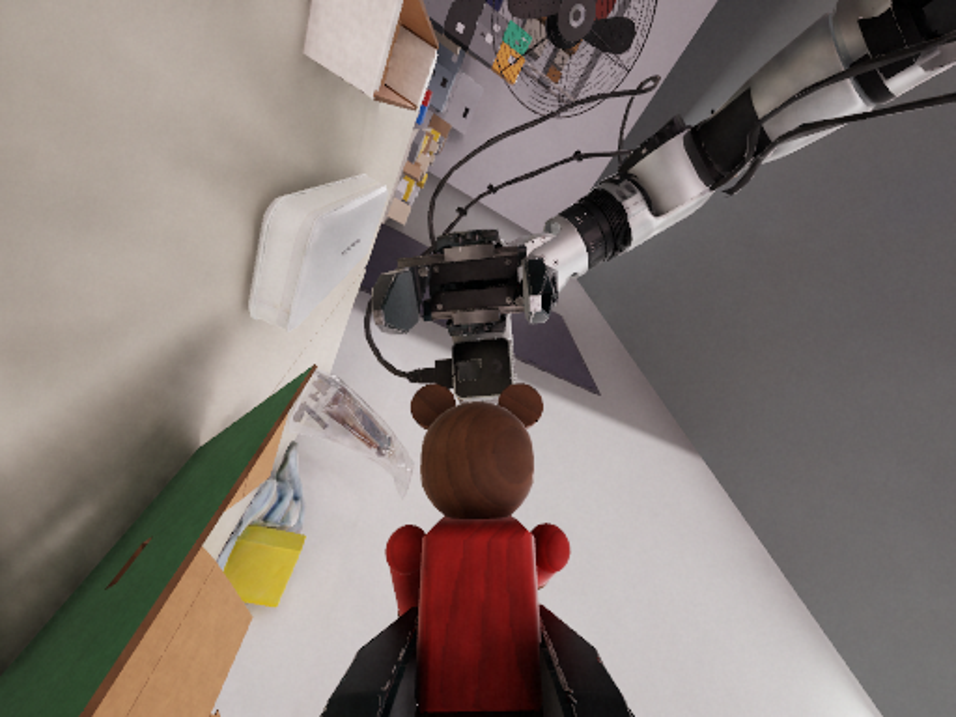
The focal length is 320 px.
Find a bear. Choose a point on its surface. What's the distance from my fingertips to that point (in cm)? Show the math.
Where the fingertips would meet: pixel (477, 613), depth ≈ 7.1 cm
Bear: pixel (480, 613), depth ≈ 5.7 cm
Ahead = object depth - fingertip depth = 5.7 - 7.1 = -1.4 cm
Right of the fingertips ≈ 0.1 cm
Down from the fingertips ≈ -1.2 cm
Total distance = √(ahead² + right² + down²) = √((-1.4)² + 0.1² + (-1.2)²) = 1.8 cm
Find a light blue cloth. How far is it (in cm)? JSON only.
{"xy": [277, 512], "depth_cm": 58.0}
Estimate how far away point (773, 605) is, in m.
1.209
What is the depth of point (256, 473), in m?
0.323
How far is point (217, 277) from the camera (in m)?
0.166
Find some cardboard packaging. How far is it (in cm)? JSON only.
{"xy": [159, 617], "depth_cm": 26.0}
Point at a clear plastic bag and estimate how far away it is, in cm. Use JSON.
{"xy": [325, 394], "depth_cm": 59.3}
